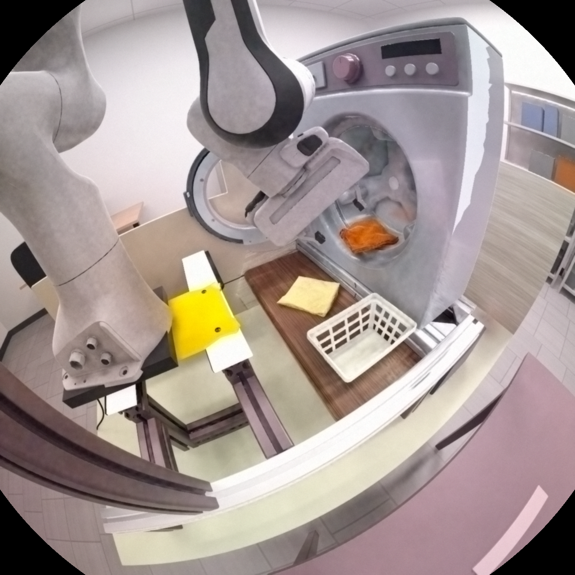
Depth of the orange cloth at (371,233) from the viewer? [millimeters]

I'd say 444 mm.

Which is farther from the spot the photo was taken from, the white plastic basket at (360,348) or the washing machine dial at (347,65)?

Probably the white plastic basket.

Given point (140,461) and the yellow cloth at (315,299), return the one closer to the camera.

Point (140,461) is nearer the lens.

What's the depth to point (346,236)? [millimeters]

I'd say 447 mm.

